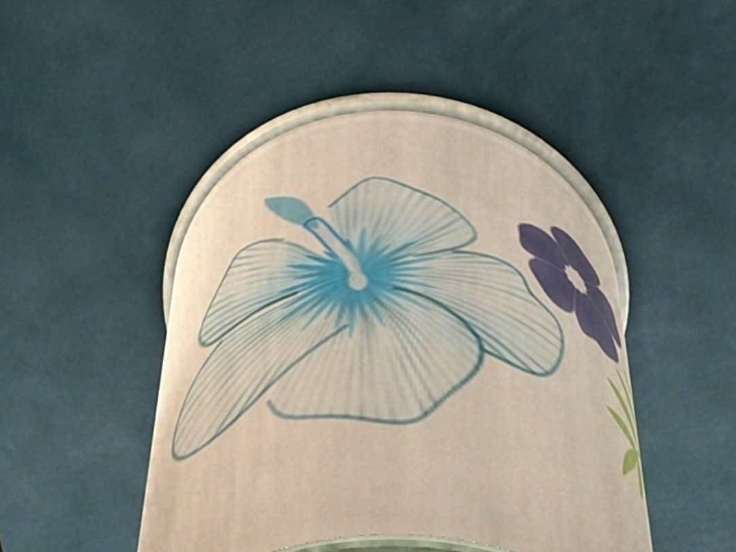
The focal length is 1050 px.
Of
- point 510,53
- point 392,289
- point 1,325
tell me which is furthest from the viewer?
point 1,325

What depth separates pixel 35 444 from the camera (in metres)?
0.19

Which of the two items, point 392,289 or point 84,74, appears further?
point 84,74

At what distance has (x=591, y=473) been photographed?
10.2 cm

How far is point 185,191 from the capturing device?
0.16m

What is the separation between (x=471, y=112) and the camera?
15.0 cm

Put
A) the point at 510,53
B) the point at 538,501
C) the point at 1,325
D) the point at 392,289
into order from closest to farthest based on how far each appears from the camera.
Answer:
1. the point at 538,501
2. the point at 392,289
3. the point at 510,53
4. the point at 1,325

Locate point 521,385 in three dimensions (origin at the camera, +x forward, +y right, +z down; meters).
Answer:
(0.106, 0.016, 0.011)

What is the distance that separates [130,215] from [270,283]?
0.164 ft

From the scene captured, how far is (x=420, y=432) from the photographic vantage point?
97 millimetres

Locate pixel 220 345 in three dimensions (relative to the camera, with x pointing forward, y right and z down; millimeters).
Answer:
(118, -17, 8)

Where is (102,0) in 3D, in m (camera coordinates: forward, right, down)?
(0.147, -0.037, -0.038)

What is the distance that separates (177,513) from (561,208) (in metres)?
0.07

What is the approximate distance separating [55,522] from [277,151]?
90 mm

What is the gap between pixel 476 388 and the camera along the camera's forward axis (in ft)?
0.34

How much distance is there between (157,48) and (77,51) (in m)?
0.01

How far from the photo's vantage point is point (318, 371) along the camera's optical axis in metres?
0.10

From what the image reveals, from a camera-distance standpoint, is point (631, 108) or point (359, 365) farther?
point (631, 108)

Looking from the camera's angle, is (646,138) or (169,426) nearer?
(169,426)

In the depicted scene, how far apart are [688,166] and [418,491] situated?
0.285 feet

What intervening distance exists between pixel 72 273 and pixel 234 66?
1.75 inches

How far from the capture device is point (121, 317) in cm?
17.3

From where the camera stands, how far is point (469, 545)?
0.09m
